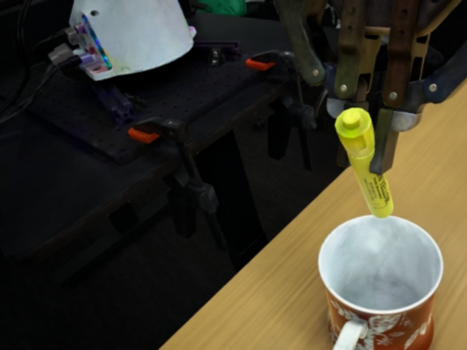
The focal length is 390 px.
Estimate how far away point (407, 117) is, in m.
0.203
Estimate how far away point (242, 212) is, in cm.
73.4
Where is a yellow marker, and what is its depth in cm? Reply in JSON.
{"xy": [382, 209], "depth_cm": 27.4}
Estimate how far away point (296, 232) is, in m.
0.454
